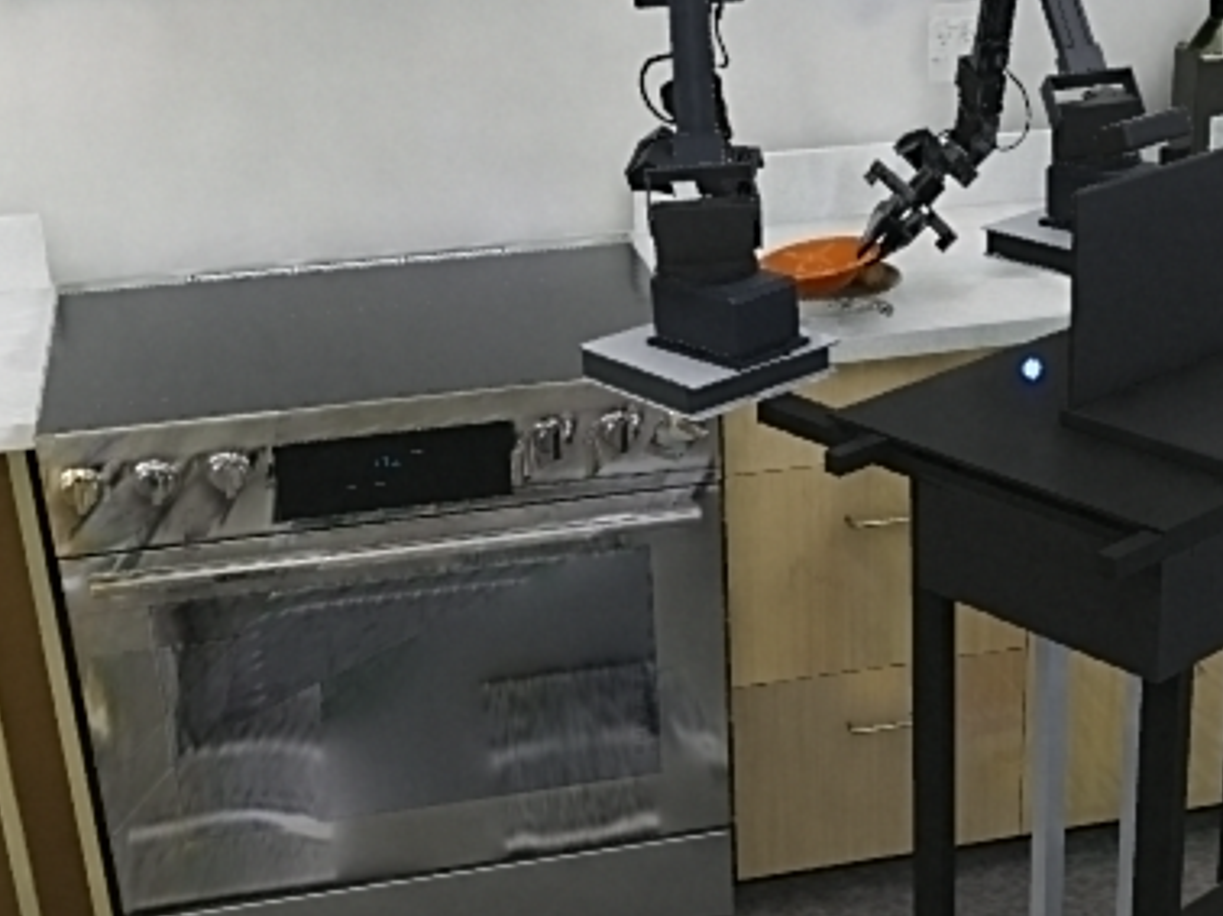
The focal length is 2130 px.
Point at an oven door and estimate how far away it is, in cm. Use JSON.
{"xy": [509, 729], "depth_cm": 277.0}
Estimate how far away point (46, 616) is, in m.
2.614
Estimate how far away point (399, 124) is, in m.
3.003
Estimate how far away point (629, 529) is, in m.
2.650
